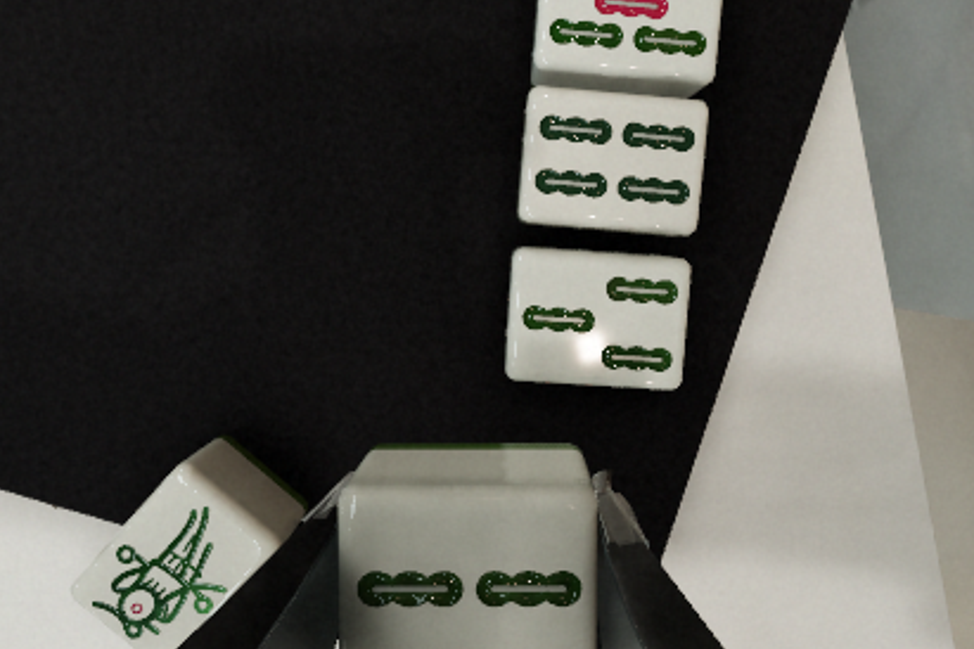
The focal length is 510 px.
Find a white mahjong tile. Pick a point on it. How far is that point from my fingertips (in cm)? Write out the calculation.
Where the fingertips would meet: at (475, 506), depth ≈ 10.4 cm
White mahjong tile: at (503, 590), depth ≈ 8.5 cm
Forward = object depth - fingertip depth = 8.5 - 10.4 = -1.9 cm
Right of the fingertips ≈ 0.6 cm
Down from the fingertips ≈ 0.5 cm
Total distance = sqrt(forward^2 + right^2 + down^2) = sqrt((-1.9)^2 + 0.6^2 + 0.5^2) = 2.1 cm
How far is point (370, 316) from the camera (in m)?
0.145
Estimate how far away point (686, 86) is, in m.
0.126
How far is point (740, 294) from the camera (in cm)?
14.7
